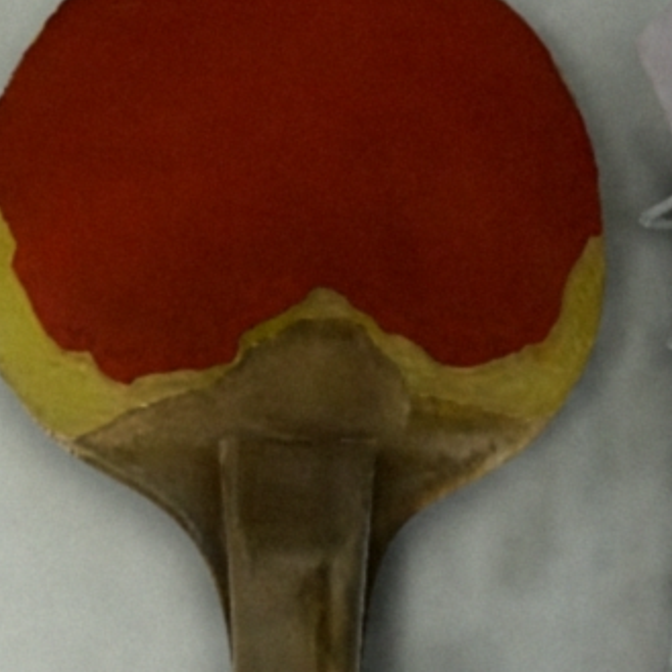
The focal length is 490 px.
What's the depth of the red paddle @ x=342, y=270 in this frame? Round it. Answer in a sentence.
The camera is 0.09 metres from the red paddle @ x=342, y=270.
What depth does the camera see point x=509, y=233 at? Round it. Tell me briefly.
Around 0.10 metres.
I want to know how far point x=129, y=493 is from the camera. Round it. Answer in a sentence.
The camera is 0.09 metres from point x=129, y=493.
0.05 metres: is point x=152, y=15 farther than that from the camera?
Yes.
